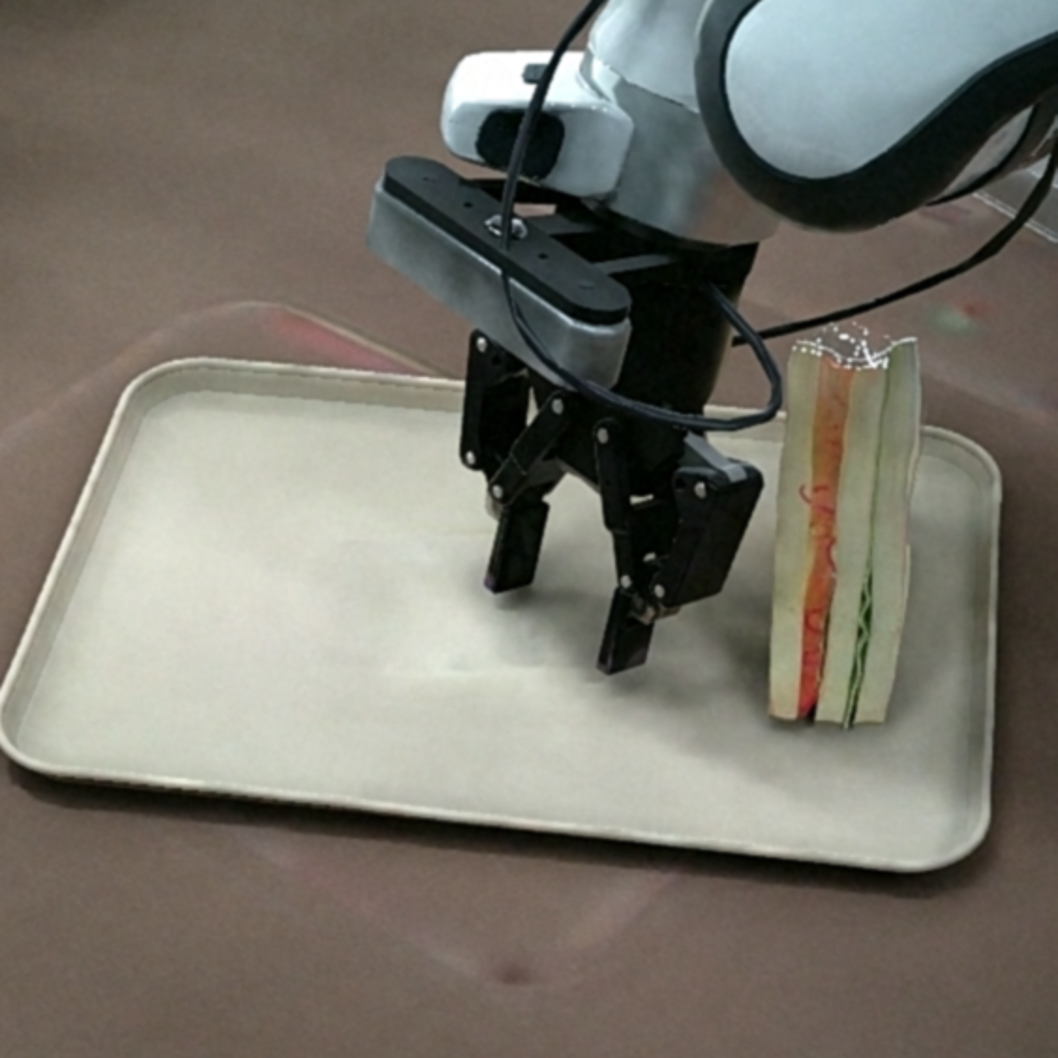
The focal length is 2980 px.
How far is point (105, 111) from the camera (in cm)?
151.3
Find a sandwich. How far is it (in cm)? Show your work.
Pixel: (826, 593)
Edges: (829, 723), (862, 326)
Apparent span = √((862 − 829)² + (723 − 326)²) = 398 px
True span ≈ 15.5 cm
Distance from the camera = focal length × true span / apparent span = 2980 × 15.5 / 398 = 116.1 cm
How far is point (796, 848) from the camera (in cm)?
109.6
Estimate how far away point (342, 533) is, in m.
1.242
